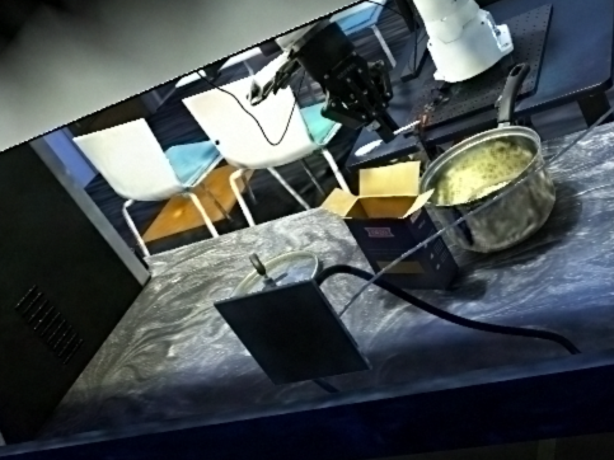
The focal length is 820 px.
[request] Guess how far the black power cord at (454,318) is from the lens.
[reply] I'd estimate 85.8 centimeters.
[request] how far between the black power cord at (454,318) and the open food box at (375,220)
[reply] Best guess: 22.3 centimeters.
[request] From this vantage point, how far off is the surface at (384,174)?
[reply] I'd estimate 107.5 centimeters.
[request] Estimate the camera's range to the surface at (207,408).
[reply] It's about 113.3 centimeters away.
